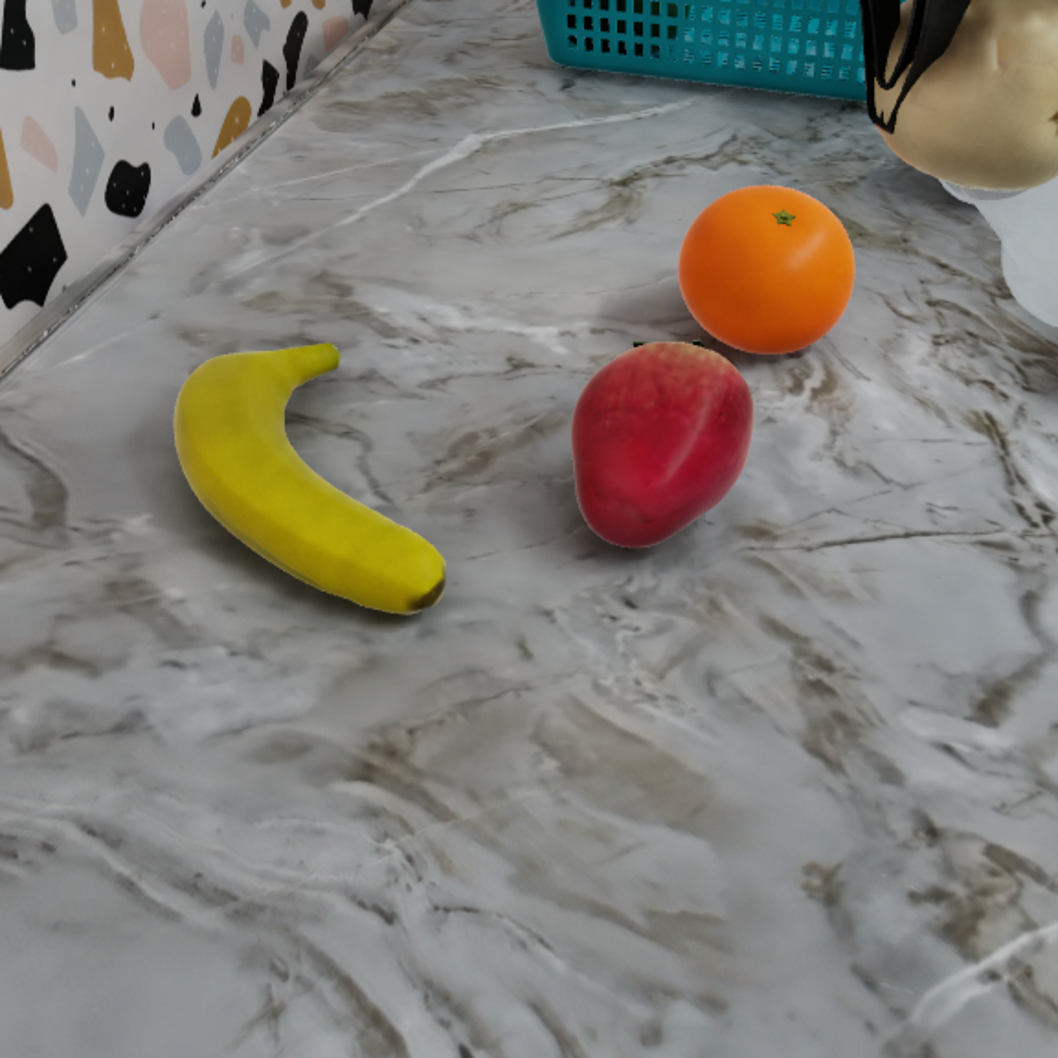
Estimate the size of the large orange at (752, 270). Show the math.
Actual span ≈ 7.0 cm
Opposite edges: (678, 270), (854, 270)
Span in the image = 854 − 678 = 176 px
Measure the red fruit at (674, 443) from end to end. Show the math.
Actual span ≈ 5.9 cm
Opposite edges: (571, 446), (750, 441)
Span in the image = √((750 − 571)² + (446 − 441)²) = 179 px
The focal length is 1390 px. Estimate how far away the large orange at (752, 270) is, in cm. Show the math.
Depth = focal length × actual span ÷ span in the image = 1390 × 7.0 ÷ 176 = 55.3 cm
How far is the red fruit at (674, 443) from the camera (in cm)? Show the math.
Depth = focal length × actual span ÷ span in the image = 1390 × 5.9 ÷ 179 = 45.8 cm
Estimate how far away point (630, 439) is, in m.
0.43
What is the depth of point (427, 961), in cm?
31.4
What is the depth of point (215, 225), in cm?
65.6
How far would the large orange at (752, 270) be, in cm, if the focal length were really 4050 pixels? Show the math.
Depth = focal length × actual span ÷ span in the image = 4050 × 7.0 ÷ 176 = 161.1 cm
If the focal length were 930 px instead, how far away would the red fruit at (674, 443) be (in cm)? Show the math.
Depth = focal length × actual span ÷ span in the image = 930 × 5.9 ÷ 179 = 30.7 cm
